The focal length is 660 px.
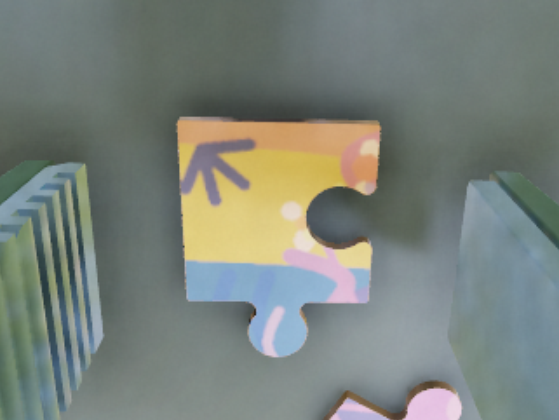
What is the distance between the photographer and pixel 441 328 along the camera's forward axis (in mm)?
113

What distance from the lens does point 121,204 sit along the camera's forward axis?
0.106 m

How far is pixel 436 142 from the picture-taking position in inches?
3.99

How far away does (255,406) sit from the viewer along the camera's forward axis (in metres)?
0.119

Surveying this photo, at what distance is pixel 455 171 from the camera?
0.103m

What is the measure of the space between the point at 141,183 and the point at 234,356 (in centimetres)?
3.4

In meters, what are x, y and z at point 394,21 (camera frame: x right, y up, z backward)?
(0.017, 0.027, -0.095)

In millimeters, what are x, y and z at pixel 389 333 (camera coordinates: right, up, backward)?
(19, -22, -113)

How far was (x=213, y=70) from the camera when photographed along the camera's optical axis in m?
0.098

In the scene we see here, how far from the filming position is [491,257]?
0.228 feet

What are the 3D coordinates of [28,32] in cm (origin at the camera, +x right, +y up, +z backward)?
(-3.5, 2.5, -9.7)

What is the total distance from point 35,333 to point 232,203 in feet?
0.140

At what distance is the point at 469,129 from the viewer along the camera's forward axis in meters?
0.101

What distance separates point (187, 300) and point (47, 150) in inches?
1.28

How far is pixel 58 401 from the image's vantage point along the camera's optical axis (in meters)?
0.073
